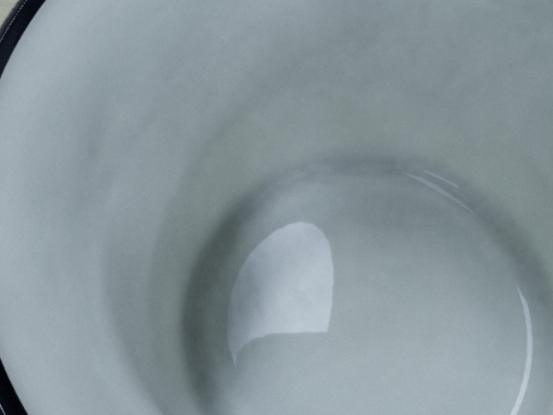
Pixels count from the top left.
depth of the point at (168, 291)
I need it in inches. ~4.5 in
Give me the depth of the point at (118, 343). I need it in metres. ~0.069 m
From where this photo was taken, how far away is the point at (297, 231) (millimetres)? ~136 mm
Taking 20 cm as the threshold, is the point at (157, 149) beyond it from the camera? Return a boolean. false
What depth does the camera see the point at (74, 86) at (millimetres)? ~72 mm
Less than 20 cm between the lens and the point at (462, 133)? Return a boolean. true
